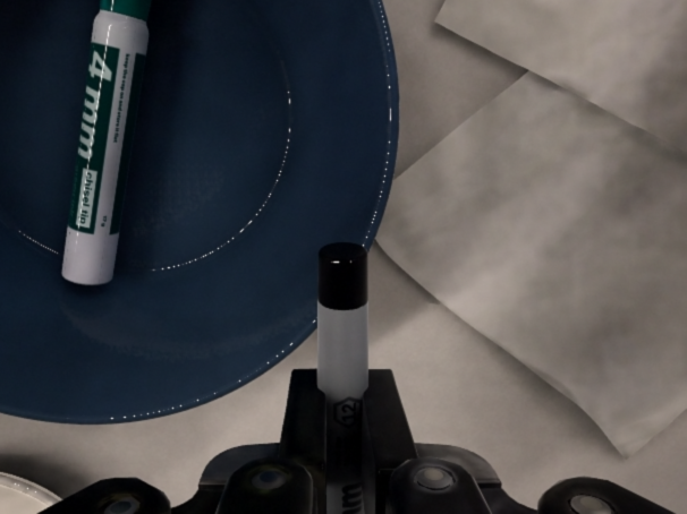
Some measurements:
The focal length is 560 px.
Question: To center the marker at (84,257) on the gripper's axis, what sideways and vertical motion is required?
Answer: 8.8 cm left, 1.7 cm up

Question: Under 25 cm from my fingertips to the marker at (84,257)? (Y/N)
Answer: Y

